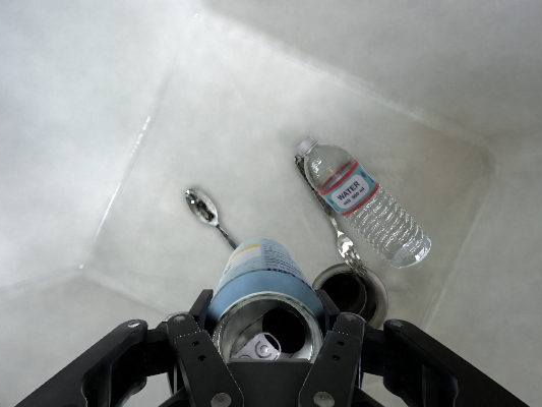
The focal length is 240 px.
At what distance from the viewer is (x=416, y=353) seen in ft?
0.296

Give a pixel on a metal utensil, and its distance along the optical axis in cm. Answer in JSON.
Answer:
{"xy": [200, 211], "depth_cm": 31.9}

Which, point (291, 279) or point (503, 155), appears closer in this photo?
point (291, 279)

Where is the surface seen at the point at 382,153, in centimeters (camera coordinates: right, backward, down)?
(15.3, -33.4, -6.9)

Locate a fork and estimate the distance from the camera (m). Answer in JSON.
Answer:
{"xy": [343, 244], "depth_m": 0.336}

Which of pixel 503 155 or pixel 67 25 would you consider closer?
pixel 67 25

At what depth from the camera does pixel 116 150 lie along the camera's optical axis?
0.927ft

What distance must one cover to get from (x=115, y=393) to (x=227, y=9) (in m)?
0.377

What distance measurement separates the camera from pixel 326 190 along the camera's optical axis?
0.285 meters

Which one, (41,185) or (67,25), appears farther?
(41,185)

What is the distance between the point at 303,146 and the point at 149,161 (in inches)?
8.06

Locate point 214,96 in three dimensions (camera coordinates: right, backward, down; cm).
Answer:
(-7.9, -32.0, -14.6)

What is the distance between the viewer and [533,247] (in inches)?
10.33

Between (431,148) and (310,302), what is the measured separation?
321mm

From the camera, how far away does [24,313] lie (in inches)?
8.34

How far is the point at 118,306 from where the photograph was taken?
27.8 cm

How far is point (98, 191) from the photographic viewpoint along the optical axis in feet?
0.927

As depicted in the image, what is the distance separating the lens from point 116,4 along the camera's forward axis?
207 mm

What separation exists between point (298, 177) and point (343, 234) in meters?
0.099

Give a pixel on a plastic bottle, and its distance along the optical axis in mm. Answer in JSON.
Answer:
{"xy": [364, 190], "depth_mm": 275}
